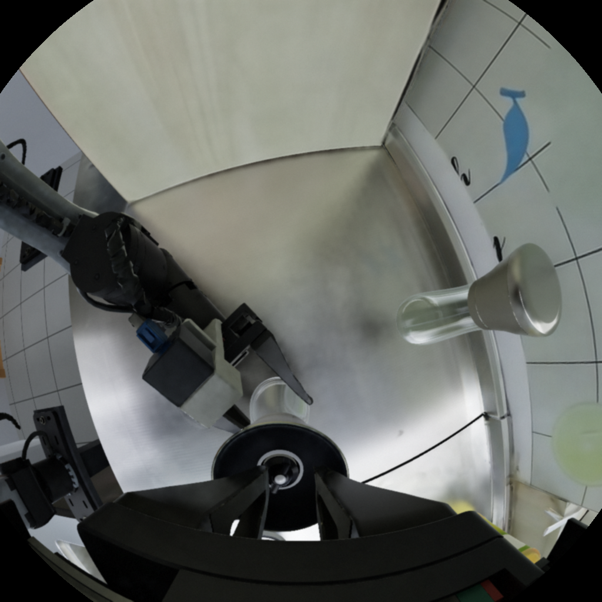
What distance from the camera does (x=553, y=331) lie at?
0.348ft

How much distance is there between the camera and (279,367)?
19.4cm

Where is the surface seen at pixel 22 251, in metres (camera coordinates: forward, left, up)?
(0.247, 0.504, 0.089)

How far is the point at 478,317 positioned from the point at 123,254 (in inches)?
9.09

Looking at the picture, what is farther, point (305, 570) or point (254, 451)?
point (254, 451)

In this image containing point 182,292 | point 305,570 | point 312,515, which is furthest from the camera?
point 182,292

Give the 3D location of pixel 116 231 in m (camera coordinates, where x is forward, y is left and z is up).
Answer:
(0.096, 0.090, 0.033)

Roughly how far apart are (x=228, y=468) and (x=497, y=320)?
0.616 ft

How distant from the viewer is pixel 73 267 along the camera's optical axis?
0.393 feet

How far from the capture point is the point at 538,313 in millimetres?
106

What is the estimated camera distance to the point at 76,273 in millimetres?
120

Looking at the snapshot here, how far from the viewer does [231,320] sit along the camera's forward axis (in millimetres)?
189

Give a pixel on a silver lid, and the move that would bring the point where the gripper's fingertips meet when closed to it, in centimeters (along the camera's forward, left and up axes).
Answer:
(524, 290), offset (1.4, -13.6, 8.4)

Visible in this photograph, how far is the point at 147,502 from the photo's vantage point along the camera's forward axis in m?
0.030

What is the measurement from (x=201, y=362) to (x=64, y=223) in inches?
6.21

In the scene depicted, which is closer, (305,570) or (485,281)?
(305,570)

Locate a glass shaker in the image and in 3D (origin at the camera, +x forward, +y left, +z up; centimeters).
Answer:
[445, 310], at (20.2, -13.0, -0.8)

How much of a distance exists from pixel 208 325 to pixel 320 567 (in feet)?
0.578

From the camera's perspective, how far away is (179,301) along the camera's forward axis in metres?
0.193
